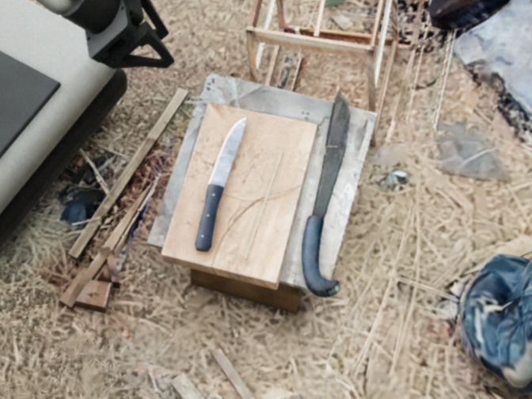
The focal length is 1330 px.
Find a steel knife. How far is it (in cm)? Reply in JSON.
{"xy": [222, 164], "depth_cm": 220.4}
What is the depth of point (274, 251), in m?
2.144
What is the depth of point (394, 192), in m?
2.445
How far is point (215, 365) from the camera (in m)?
2.257
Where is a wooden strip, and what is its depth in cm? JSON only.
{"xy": [111, 199], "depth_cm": 241.1}
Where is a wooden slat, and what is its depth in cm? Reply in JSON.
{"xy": [117, 232], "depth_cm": 237.3}
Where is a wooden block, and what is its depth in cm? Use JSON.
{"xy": [236, 211], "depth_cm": 217.7}
